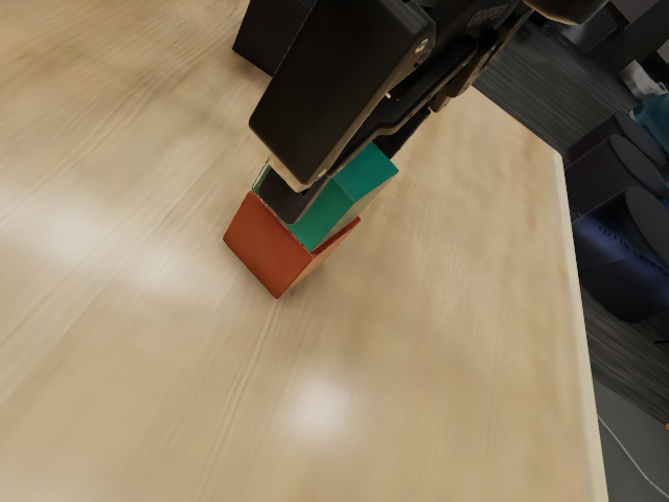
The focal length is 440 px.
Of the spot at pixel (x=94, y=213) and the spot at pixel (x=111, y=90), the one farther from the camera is the spot at pixel (x=111, y=90).
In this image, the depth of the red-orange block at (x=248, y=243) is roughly 0.252m.
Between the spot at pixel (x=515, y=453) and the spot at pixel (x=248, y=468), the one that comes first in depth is the spot at pixel (x=248, y=468).
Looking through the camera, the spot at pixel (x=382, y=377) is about 0.271m away.
